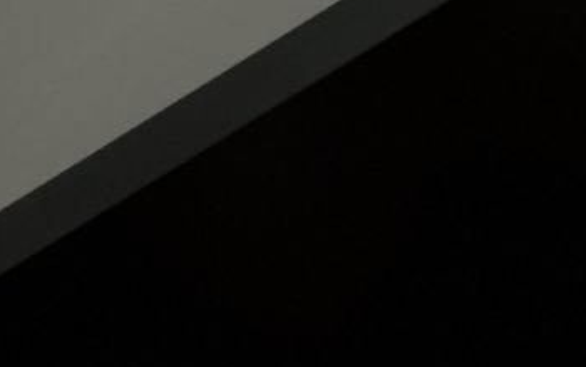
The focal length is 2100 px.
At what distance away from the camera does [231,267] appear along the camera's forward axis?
0.178 m

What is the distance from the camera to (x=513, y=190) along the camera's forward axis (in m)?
0.167

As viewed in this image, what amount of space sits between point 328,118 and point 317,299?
0.017 meters

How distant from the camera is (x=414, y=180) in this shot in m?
0.173

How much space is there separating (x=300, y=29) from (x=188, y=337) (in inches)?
1.15

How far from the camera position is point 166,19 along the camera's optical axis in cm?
19.9

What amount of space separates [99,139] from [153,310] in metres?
0.023

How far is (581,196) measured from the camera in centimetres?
16.4

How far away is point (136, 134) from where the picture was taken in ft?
0.623

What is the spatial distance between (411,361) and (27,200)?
45 mm

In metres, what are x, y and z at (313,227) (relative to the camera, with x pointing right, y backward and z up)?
(0.002, -0.176, -0.004)

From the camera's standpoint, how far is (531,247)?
164 mm

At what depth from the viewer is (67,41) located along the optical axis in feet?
0.670

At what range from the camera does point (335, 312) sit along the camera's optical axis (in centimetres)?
17.1

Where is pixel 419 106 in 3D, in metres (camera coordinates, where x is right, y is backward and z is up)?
(0.011, -0.175, 0.006)

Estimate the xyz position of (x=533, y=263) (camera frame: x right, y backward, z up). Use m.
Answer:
(0.019, -0.164, -0.006)

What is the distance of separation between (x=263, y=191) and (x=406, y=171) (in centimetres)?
1.4
